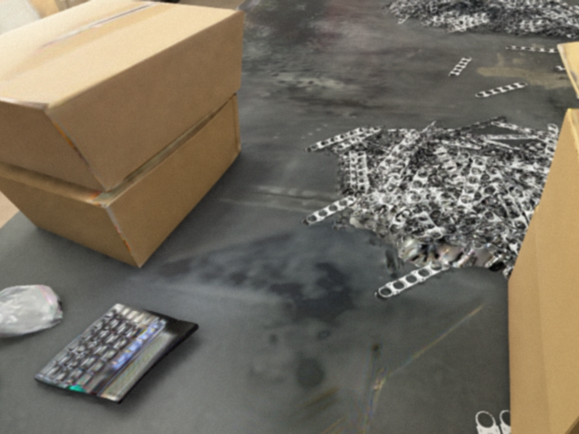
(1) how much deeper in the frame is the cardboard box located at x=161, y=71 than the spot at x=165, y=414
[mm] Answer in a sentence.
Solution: The cardboard box located at x=161, y=71 sits 99 mm further back.
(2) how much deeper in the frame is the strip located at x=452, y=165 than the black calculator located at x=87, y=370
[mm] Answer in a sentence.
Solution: The strip located at x=452, y=165 sits 165 mm further back.
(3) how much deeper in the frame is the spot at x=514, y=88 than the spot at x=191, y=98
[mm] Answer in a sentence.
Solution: The spot at x=514, y=88 sits 296 mm further back.
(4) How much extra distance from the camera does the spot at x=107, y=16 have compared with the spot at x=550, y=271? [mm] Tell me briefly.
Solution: by 319 mm
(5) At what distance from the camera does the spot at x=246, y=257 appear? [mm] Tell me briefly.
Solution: Approximately 624 mm.
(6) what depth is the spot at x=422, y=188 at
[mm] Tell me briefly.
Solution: About 652 mm.
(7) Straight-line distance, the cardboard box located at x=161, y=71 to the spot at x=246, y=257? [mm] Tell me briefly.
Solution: 274 mm
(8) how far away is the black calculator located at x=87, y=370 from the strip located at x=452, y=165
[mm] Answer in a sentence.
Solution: That's roughly 559 mm.
